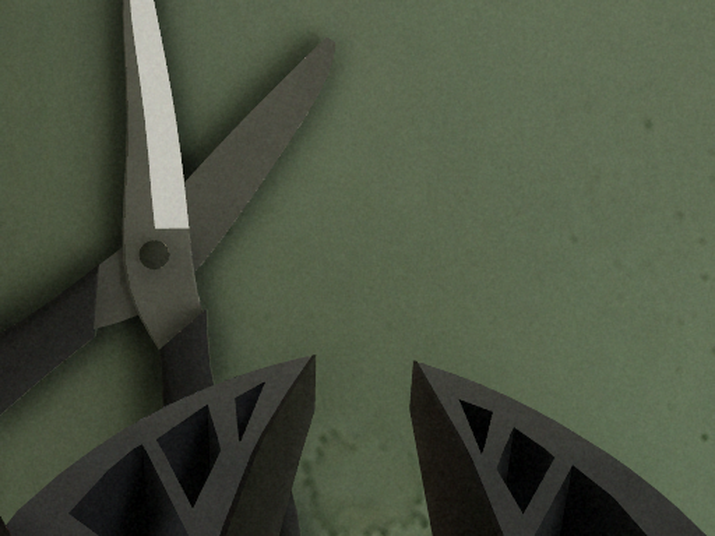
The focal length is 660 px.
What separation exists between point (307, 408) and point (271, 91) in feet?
0.33

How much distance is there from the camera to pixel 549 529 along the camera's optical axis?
0.08 m

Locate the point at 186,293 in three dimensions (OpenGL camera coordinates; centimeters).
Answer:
(-4.7, -0.7, -18.2)

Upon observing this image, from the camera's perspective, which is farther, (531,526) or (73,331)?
(73,331)

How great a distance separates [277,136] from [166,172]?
0.03 meters

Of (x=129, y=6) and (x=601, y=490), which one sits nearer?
(x=601, y=490)

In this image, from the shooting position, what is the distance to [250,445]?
82 millimetres

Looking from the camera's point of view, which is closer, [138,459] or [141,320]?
[138,459]

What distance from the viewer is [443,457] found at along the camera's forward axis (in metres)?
0.09

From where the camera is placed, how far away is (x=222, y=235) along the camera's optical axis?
0.605 feet

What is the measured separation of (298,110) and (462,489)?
12.8 cm

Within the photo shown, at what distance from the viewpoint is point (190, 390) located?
0.18m

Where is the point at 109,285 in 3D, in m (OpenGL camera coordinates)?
(-0.068, -0.005, -0.182)

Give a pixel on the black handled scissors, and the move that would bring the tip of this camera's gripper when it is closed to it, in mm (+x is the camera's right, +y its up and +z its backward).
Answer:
[183, 211], offset (-49, 43, -59)

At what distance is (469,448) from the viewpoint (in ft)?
0.27

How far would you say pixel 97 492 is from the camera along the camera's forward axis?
0.243 ft

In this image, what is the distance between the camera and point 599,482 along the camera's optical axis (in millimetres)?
77
